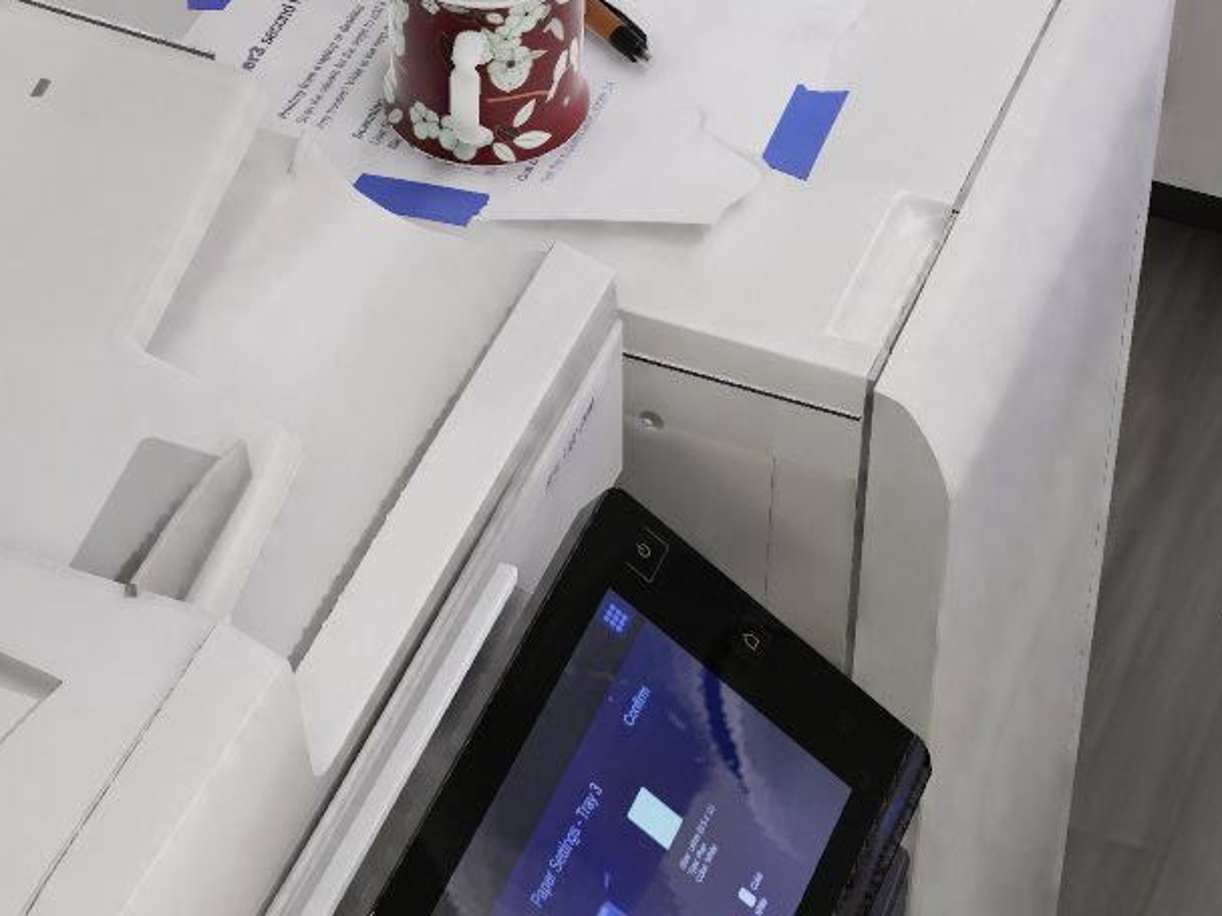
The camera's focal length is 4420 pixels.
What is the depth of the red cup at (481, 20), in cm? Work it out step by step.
Real size ≈ 8.4 cm
Endpoints: (389, 20), (583, 20)
Apparent size = 583 − 389 = 194 px
Distance = focal length × real size ÷ apparent size = 4420 × 8.4 ÷ 194 = 191.4 cm
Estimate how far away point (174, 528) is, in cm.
158.7
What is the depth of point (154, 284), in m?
1.704
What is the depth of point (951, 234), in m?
1.942
